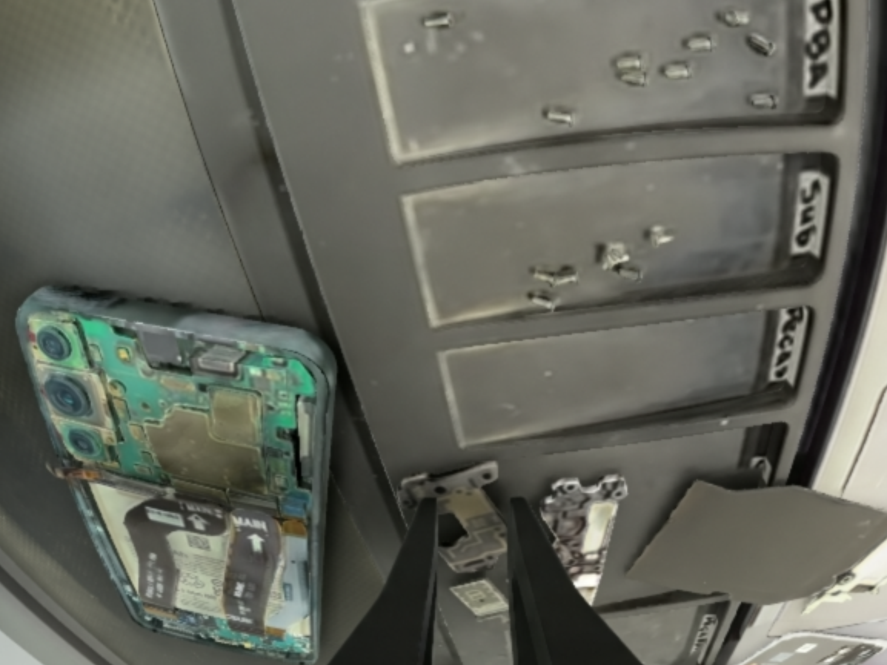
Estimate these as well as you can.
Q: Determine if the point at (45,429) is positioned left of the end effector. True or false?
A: true
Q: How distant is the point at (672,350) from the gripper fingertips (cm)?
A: 5.6 cm
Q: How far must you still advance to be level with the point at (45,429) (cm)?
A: 1.0 cm
